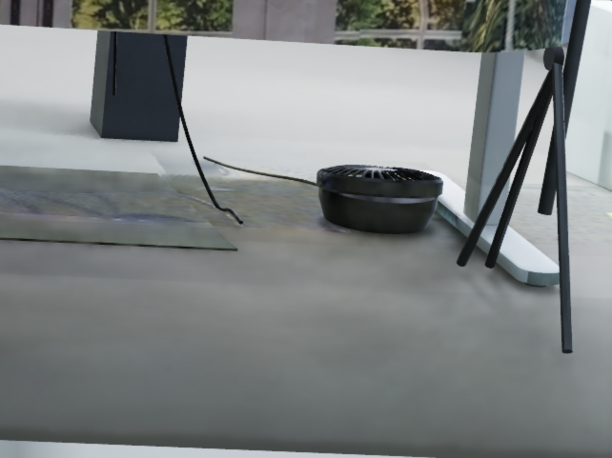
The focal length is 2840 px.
Question: Would the floor fan make it through a 0.8 feet-wide passage? Reply YES or NO.
Answer: YES.

